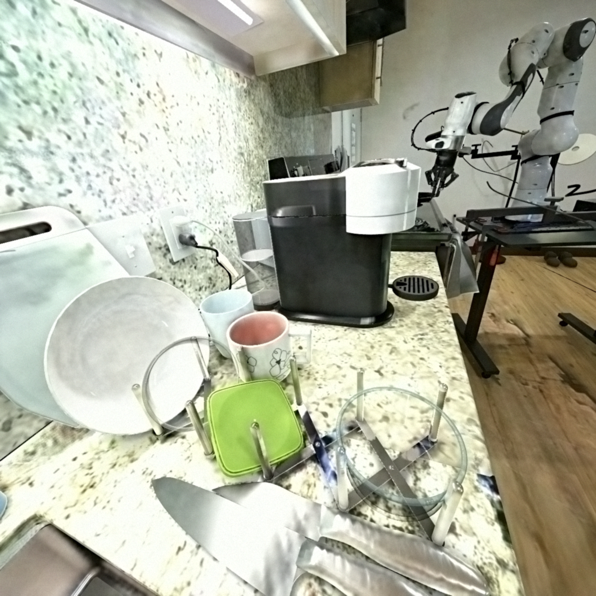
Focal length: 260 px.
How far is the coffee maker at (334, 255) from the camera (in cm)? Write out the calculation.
Physical size ≈ 29.7 cm
Edge pixels: (330, 324), (341, 172)
Size in pixels = √((341 - 330)² + (324 - 172)²) = 152 px
Depth = focal length · physical size / size in pixels = 260 · 29.7 / 152 = 50.8 cm
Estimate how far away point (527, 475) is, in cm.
101.2
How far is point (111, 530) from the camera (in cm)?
26.9
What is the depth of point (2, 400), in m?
0.35
